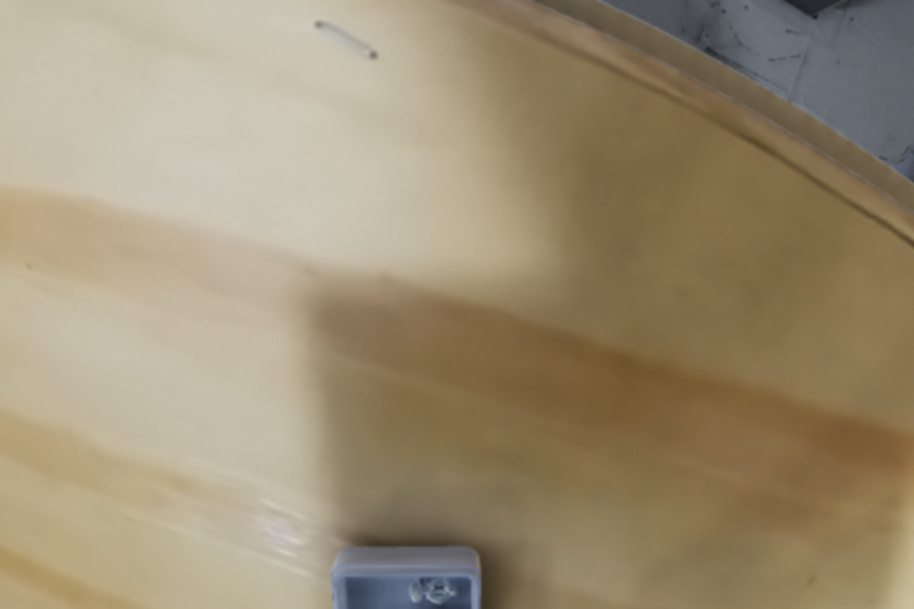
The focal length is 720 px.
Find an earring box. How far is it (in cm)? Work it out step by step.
Location: (389, 595)
Endpoints: (333, 608), (480, 608)
Size in the image = 480 − 333 = 147 px
Real size ≈ 2.4 cm
Distance = focal length × real size / size in the image = 720 × 2.4 / 147 = 11.8 cm
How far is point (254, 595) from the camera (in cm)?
12.6
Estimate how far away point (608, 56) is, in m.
0.104
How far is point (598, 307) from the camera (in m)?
0.113
